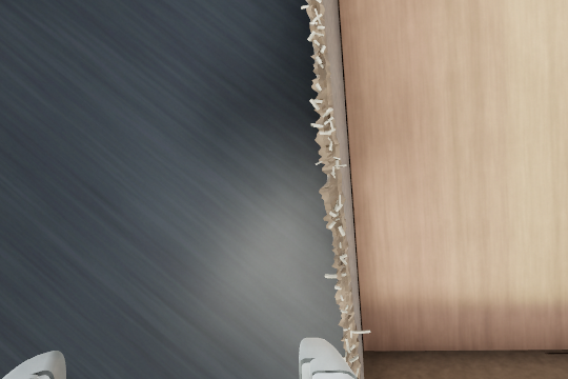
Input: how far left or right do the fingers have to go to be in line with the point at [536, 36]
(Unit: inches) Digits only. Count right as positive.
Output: 3
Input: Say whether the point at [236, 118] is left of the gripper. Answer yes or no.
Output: yes
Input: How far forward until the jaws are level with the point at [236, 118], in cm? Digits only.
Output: 8
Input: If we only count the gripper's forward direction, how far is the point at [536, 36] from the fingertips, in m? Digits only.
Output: 0.06
